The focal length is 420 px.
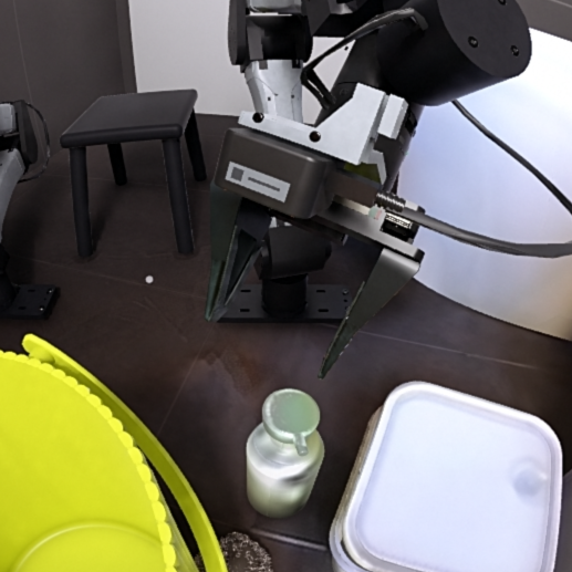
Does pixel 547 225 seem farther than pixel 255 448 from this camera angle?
Yes

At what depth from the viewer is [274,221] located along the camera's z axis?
0.478 meters

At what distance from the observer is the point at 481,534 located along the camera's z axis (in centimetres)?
24.9

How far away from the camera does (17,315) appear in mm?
555

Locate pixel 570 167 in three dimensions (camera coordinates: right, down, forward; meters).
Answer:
(0.346, -0.145, 0.420)

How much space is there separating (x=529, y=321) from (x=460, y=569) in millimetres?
473

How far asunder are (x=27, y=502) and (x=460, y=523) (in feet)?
1.214

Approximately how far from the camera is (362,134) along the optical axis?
0.142 m

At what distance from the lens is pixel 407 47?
168mm

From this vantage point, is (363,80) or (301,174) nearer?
(301,174)

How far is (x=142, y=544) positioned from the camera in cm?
35.1

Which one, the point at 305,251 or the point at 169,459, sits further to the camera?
the point at 305,251

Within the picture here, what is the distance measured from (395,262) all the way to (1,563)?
449 mm

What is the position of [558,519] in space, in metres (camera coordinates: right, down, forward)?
(0.214, 0.179, 0.246)

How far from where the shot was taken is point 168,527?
5.62 inches

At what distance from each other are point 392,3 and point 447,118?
0.331m

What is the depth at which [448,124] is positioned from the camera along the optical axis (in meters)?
0.478
